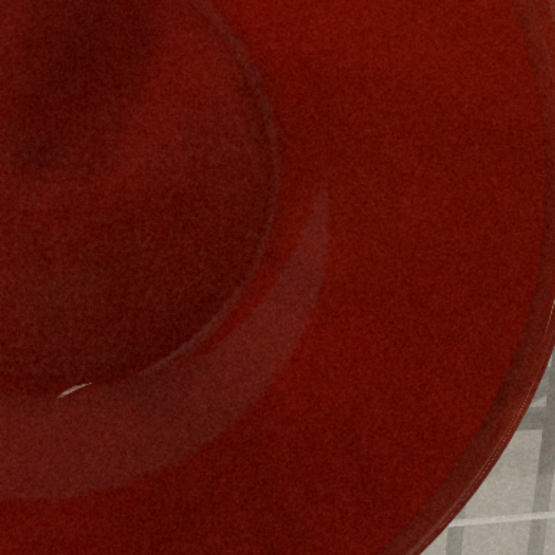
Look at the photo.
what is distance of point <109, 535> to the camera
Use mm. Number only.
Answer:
196
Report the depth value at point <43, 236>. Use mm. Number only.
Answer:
200
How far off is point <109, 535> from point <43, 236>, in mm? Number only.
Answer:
58
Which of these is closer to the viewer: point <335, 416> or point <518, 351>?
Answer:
point <518, 351>
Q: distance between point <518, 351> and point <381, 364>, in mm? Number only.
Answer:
30
